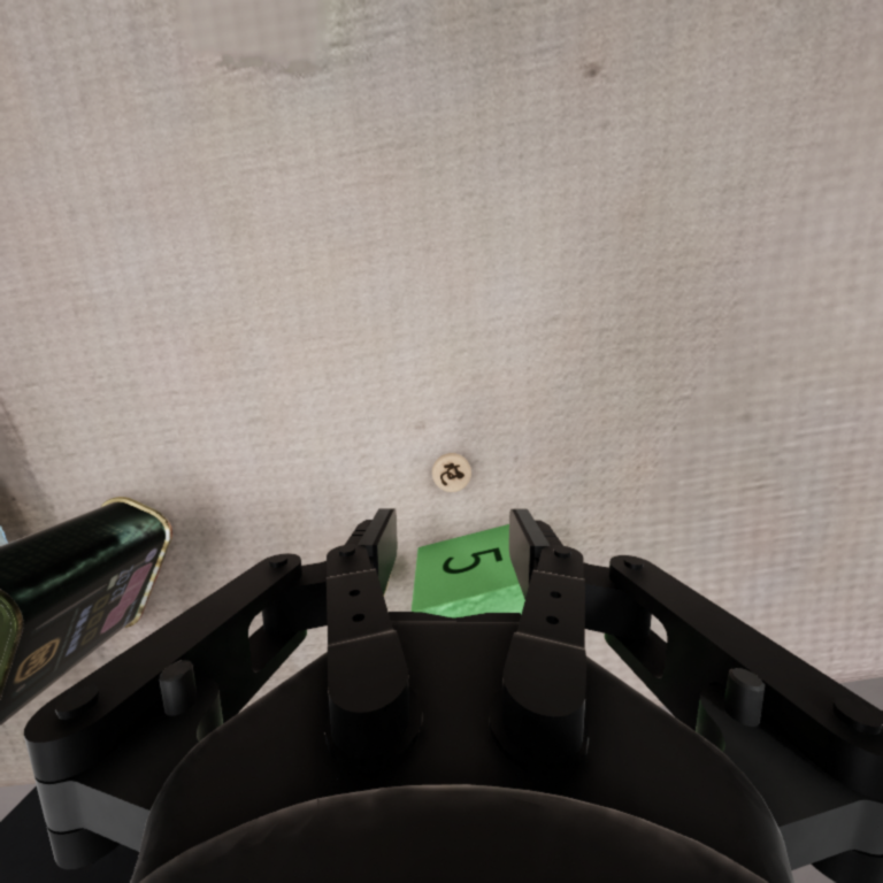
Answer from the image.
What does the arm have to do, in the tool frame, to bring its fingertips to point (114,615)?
left: 0.210 metres, down: 0.081 metres and forward: 0.055 metres
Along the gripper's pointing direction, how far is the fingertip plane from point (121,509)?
0.069 metres
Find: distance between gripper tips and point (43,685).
0.237 metres
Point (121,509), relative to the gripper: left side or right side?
left
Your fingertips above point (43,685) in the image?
yes
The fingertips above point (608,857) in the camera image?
yes
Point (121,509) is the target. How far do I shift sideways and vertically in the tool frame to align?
left: 0.209 metres and down: 0.018 metres
